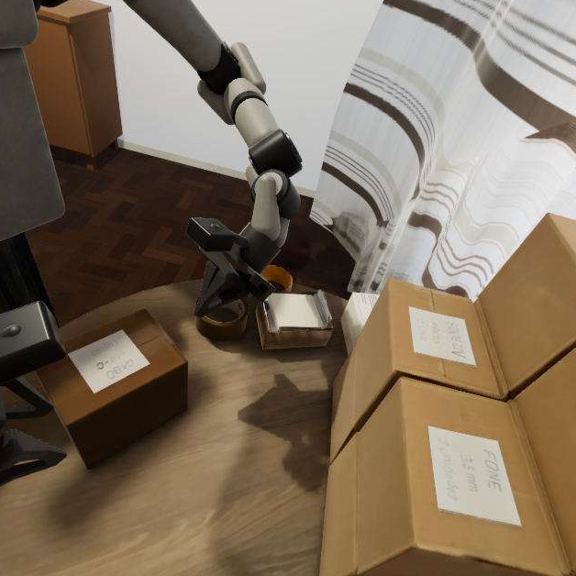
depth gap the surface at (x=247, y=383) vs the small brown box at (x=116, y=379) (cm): 17.6
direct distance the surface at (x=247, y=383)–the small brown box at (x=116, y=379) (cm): 22.8
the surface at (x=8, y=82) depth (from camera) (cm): 54.1
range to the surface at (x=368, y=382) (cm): 43.6
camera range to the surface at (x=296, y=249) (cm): 219.8
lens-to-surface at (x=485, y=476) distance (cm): 29.7
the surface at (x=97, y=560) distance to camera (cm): 40.3
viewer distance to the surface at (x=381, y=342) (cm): 42.8
